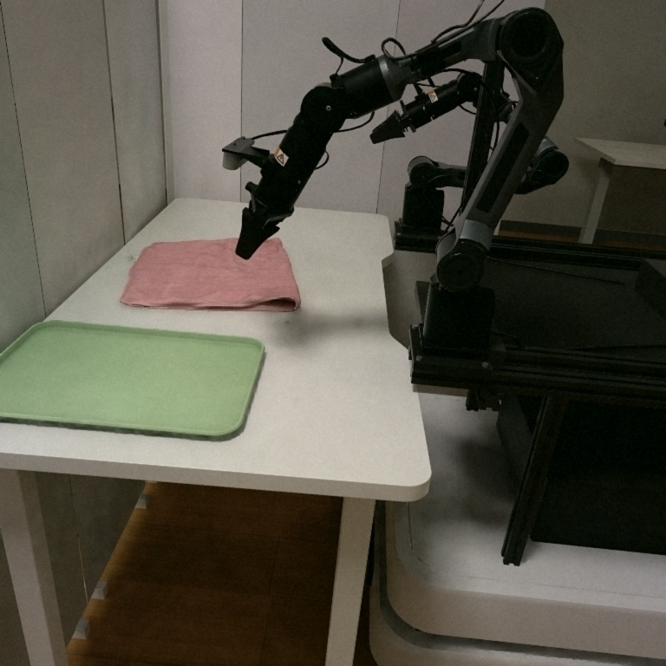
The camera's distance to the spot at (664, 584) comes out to 1.1 m.
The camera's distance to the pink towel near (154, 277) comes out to 1.2 m.
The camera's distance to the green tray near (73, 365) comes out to 0.9 m.
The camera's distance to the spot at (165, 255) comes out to 1.3 m.
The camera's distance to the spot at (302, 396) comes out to 0.9 m.
